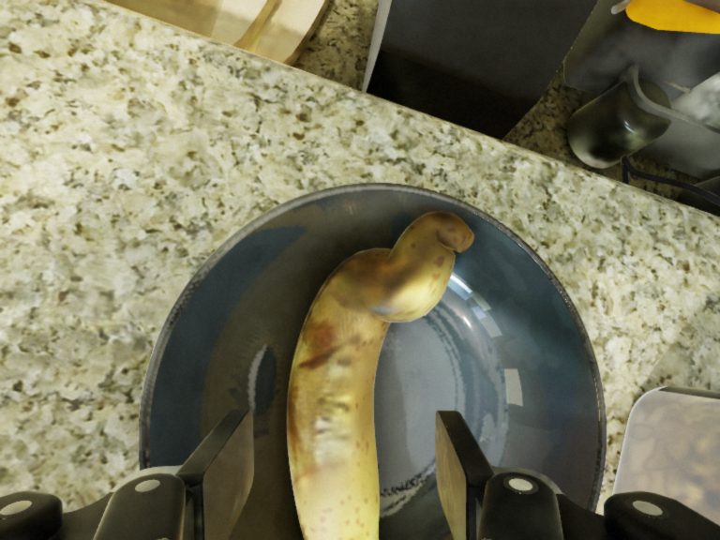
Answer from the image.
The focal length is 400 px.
[request] Is the banana at pixel (323, 362) less than 40 cm away from where the picture was taken?
[reply] yes
[request] Is pixel (524, 66) less than 49 cm away from where the picture was taken?
[reply] yes
[request] Is pixel (395, 69) less than 70 cm away from where the picture was taken?
[reply] yes
[request] Is pixel (327, 62) less than 59 cm away from where the picture was taken?
[reply] yes
[request] Is pixel (652, 43) less than 58 cm away from where the picture was taken?
[reply] yes
[request] Is pixel (277, 192) less than 50 cm away from where the picture was taken?
[reply] yes
[request] Estimate the camera's range to pixel (158, 412). Answer in a sentence.
[reply] I'd say 14.5 cm.
[request] What's the camera depth reading for pixel (477, 168)? Tell me briefly.
[reply] Roughly 25.6 cm from the viewpoint.
